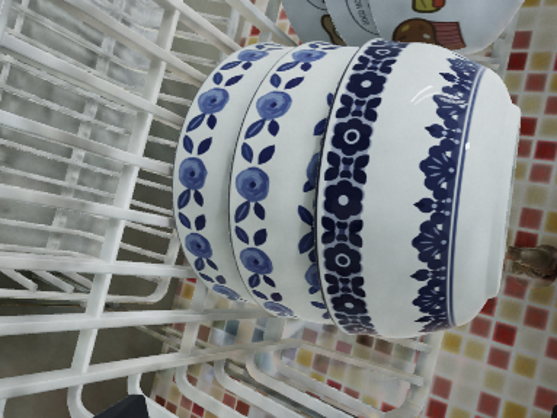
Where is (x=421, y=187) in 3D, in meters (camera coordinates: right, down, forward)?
(0.052, -0.008, 0.153)

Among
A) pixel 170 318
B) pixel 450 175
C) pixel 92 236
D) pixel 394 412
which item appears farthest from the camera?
pixel 92 236

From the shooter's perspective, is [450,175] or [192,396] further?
[192,396]

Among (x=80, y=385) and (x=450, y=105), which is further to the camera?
(x=80, y=385)

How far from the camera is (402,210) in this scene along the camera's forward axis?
15.5cm

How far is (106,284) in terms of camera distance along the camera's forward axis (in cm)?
19.6

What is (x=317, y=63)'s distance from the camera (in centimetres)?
19.3

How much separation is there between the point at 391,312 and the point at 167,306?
1.867 ft

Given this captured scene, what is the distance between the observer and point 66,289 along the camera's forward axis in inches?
16.47

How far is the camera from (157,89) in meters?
0.202

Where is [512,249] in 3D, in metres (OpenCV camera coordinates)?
(0.212, 0.037, 0.368)

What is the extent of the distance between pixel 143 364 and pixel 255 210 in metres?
0.100

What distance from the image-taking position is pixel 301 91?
7.22 inches

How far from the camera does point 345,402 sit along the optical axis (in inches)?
10.90

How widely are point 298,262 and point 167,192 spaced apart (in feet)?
1.654

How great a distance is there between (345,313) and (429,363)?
0.524ft

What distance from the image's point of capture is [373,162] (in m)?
0.158
